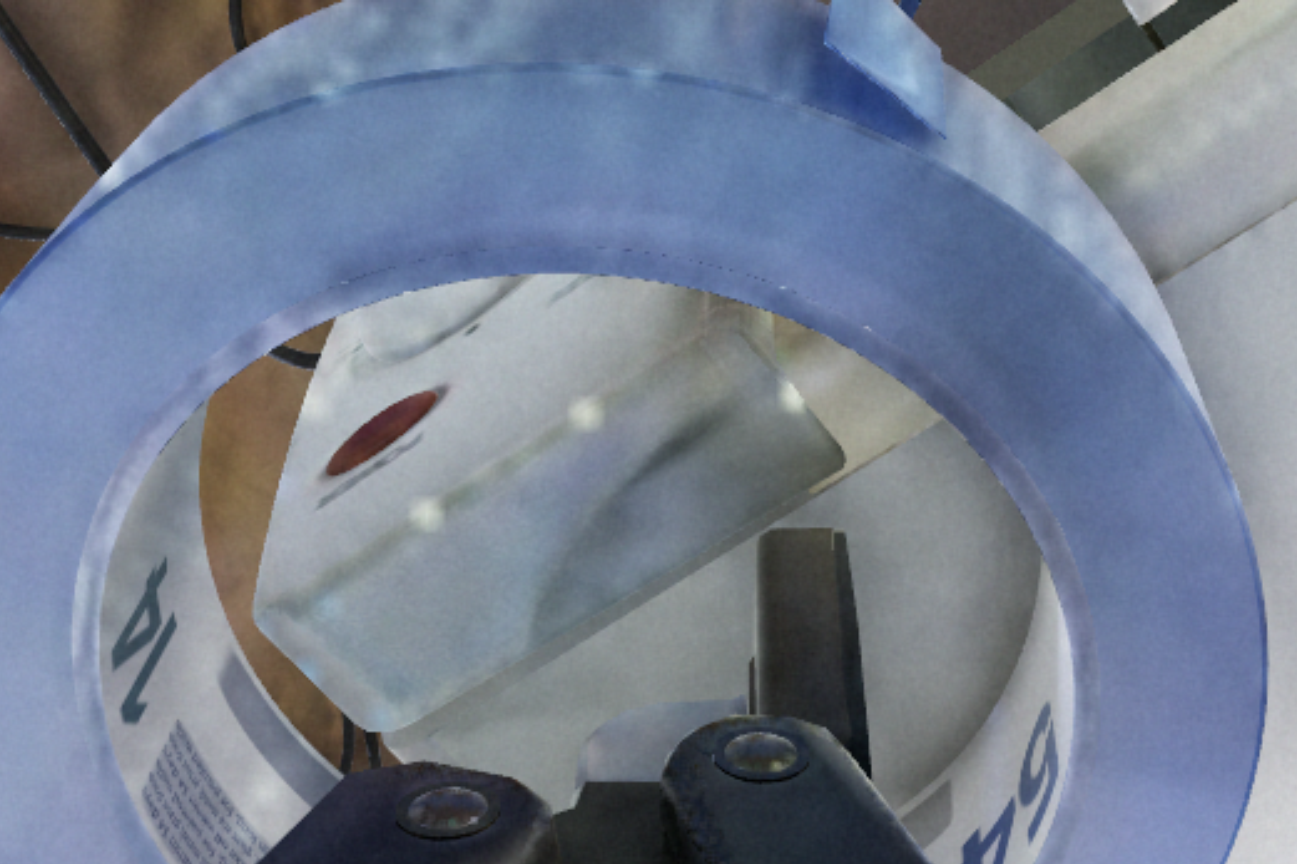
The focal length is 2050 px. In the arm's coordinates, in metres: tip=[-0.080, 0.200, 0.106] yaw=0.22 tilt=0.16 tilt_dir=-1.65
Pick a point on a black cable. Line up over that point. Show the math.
Black cable: at (41, 80)
Spot straight below the gripper: (1063, 544)
Error right in the picture ~ -0.141 m
Error up in the picture ~ -0.011 m (measured parallel to the ground, though from here the point appears above the landing spot)
Picture right, in the arm's axes = (cos(yaw), sin(yaw)) = (cos(0.22), sin(0.22)) = (0.976, 0.218)
Picture up, in the arm's axes = (-sin(yaw), cos(yaw)) = (-0.218, 0.976)
Move = error right * picture right + error up * picture up = -0.141 * (0.976, 0.218) + (-0.011) * (-0.218, 0.976) = (-0.135, -0.041) m
Goal = tip + move = (-0.080, 0.200) + (-0.135, -0.041) = (-0.215, 0.159) m
Length of the move = sqrt((-0.135)**2 + (-0.041)**2) = 0.141 m
Lined up already (within 0.02 m)? 0.141 >= 0.02, so no
